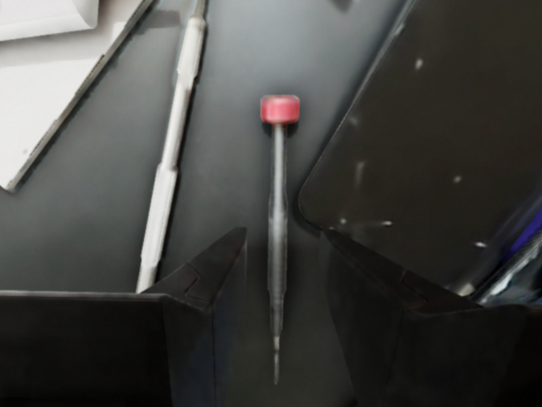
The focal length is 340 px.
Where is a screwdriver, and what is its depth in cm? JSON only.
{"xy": [288, 108], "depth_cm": 11.7}
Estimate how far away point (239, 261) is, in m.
0.086
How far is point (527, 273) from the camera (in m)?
0.126
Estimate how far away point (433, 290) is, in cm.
6.5
